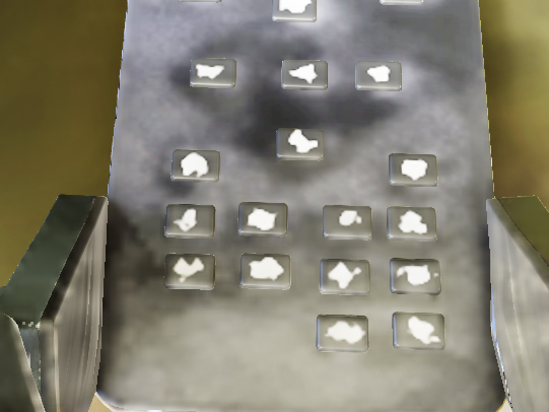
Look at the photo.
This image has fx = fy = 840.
Q: Which has the larger depth value, point [33, 359] or point [366, 232]? Use a full sentence.
A: From the camera's viewpoint, the farther of point [33, 359] and point [366, 232] is point [366, 232].
Q: Work out how far point [366, 232] is from point [33, 359]. Use a full sentence.
A: Between point [366, 232] and point [33, 359], the distance is 0.051 meters.
Q: So how much further back is point [248, 81] than point [60, 248], then? Use a full sentence.
A: Along the optical axis, point [248, 81] is offset behind point [60, 248] by 0.026 meters.
Q: What's the z-distance of point [423, 343] from the camera? Use a full sentence.
A: Point [423, 343] has a depth from the camera of 0.115 meters.
